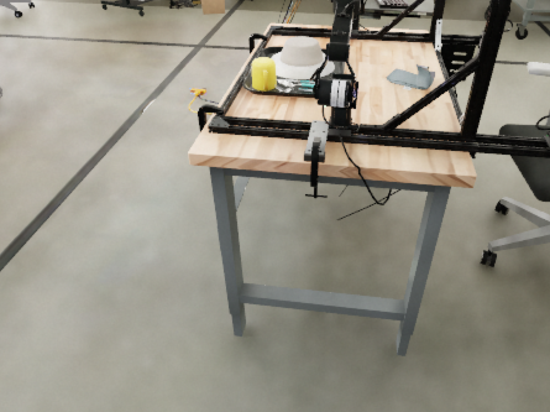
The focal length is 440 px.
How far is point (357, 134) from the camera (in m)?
1.282
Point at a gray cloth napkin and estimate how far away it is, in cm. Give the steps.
Location: (417, 79)
Edge pixels: (385, 77), (434, 77)
Size in pixels = 434 - 385 = 49 px
Real size ≈ 17.5 cm
Distance from the camera = focal length · real size / size in pixels = 440 · 17.5 / 49 = 157.1 cm
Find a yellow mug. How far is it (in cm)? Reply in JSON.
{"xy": [260, 68], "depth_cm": 147.2}
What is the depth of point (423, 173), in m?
1.131
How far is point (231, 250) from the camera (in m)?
1.412
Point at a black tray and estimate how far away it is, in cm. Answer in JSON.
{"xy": [296, 93], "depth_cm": 145.1}
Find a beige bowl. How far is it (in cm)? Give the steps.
Location: (312, 51)
Edge pixels: (281, 51), (321, 51)
Size in pixels = 321 - 281 = 40 px
Real size ≈ 14.6 cm
Distance from the camera = focal length · real size / size in pixels = 440 · 14.6 / 40 = 160.6 cm
